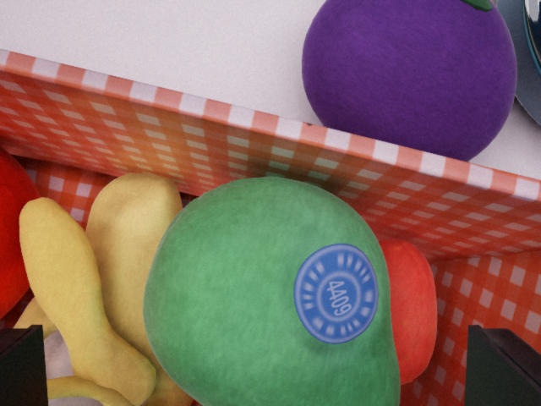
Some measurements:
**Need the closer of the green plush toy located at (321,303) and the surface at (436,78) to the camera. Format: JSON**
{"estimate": "green plush toy located at (321,303)"}

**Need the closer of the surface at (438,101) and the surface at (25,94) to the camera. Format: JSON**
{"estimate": "surface at (25,94)"}

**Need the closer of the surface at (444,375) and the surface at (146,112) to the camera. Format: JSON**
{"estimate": "surface at (146,112)"}

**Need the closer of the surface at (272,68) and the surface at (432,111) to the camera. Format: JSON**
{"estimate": "surface at (432,111)"}

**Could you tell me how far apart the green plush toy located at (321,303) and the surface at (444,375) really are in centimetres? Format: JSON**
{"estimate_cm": 8.6}

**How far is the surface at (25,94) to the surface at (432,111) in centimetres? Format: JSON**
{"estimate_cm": 11.2}

